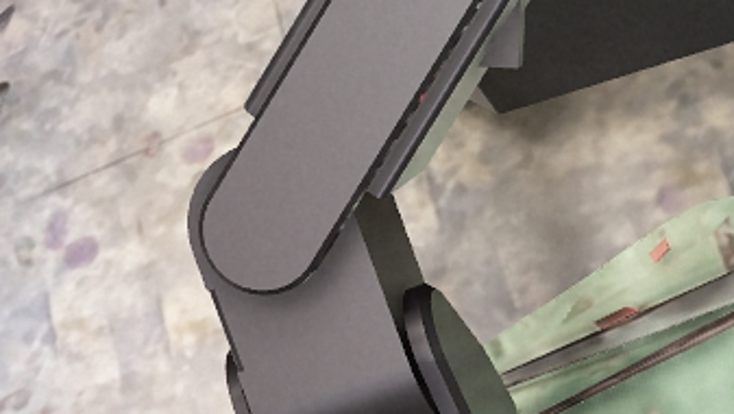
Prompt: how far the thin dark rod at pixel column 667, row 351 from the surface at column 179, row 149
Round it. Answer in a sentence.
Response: The distance from the thin dark rod at pixel column 667, row 351 to the surface at column 179, row 149 is 0.3m.

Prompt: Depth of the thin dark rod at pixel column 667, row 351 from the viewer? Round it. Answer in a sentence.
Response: Relative to the camera, the thin dark rod at pixel column 667, row 351 sits at a depth of 1.4m.

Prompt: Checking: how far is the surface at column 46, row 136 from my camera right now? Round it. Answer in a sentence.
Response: The image puts the surface at column 46, row 136 at a depth of 1.6m.

